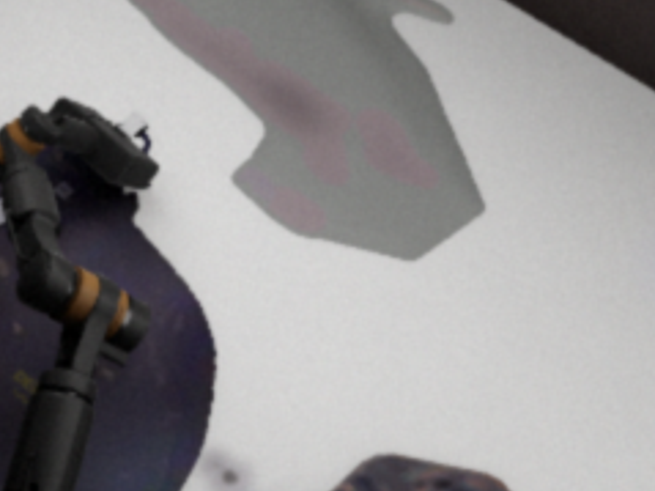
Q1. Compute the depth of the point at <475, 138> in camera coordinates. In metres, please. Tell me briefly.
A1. 2.44 metres, roughly.

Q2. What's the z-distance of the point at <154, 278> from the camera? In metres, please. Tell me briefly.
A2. Looks like 2.25 metres.

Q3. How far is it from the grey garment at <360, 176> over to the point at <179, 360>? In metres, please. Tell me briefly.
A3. My estimate is 0.39 metres.

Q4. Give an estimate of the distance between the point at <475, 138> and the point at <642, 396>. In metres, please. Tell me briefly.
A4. Best guess: 0.46 metres.

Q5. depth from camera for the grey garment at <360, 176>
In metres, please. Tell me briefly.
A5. It's roughly 2.37 metres from the lens.

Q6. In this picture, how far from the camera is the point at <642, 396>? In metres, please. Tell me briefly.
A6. I'd say 2.24 metres.

